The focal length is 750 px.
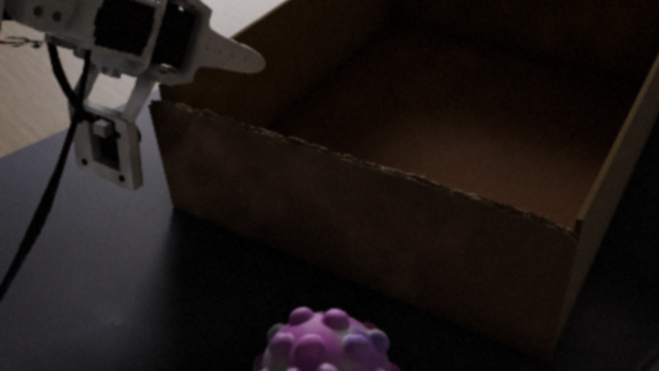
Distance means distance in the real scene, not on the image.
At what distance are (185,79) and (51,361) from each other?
0.16 m

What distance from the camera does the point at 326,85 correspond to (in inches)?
23.04

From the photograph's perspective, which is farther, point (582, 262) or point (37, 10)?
point (582, 262)

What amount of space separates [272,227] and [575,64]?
0.31m

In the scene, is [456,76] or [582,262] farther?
[456,76]

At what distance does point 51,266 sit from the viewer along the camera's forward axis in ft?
1.42

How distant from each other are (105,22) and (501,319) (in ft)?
0.77

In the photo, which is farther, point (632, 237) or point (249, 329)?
point (632, 237)

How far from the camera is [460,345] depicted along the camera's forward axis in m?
0.39

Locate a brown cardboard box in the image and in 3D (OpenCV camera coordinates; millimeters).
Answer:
(406, 102), at (58, -62, 564)

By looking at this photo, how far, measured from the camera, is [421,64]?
1.999ft

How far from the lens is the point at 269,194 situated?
416 mm

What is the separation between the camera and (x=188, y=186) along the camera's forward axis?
0.45 meters

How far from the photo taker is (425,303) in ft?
1.31

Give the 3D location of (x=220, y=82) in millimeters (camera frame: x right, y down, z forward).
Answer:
(-69, -66, 472)

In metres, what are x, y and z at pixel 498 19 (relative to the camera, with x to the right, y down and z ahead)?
(0.139, -0.137, 0.617)

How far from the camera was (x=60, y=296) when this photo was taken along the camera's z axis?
1.365 ft

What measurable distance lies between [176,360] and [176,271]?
0.06 m
